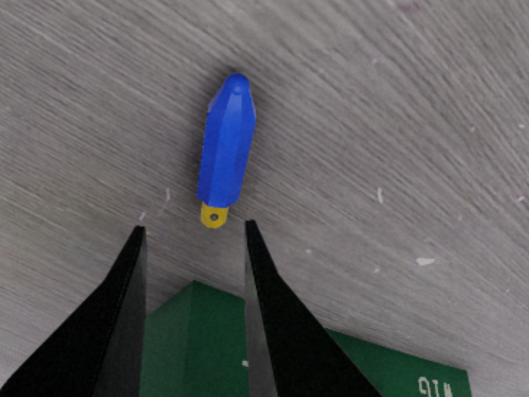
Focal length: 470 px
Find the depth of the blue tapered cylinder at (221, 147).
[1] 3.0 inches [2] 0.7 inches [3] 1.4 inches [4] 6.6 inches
[4] 6.6 inches
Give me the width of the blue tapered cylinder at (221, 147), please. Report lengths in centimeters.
1.7 centimeters
